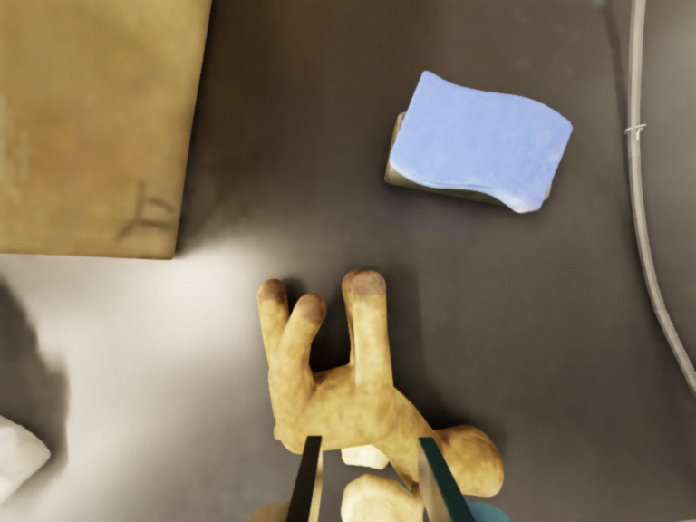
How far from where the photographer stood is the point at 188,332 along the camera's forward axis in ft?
0.676

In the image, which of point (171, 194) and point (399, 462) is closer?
point (399, 462)

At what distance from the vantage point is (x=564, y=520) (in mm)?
200

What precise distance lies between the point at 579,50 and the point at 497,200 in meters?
0.162

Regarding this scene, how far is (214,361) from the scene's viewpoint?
20.5cm

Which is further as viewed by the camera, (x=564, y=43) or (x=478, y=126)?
(x=564, y=43)

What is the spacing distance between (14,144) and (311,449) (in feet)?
0.601

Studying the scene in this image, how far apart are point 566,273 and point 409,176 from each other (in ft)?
0.559

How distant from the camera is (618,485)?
201 mm

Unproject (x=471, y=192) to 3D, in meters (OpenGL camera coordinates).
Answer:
(0.102, 0.057, -0.191)

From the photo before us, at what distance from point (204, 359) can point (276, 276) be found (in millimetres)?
98

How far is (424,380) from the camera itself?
0.204 meters

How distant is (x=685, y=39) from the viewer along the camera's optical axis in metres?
0.208

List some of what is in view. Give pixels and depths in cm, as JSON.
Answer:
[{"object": "cable", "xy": [637, 53], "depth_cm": 17.1}, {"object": "blue wavy block", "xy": [463, 152], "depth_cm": 15.7}, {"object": "brown plush toy", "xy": [320, 404], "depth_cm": 15.4}]

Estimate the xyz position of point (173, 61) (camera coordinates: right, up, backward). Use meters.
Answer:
(-0.135, 0.155, -0.178)

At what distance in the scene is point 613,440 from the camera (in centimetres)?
20.1

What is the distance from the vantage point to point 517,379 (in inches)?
7.99
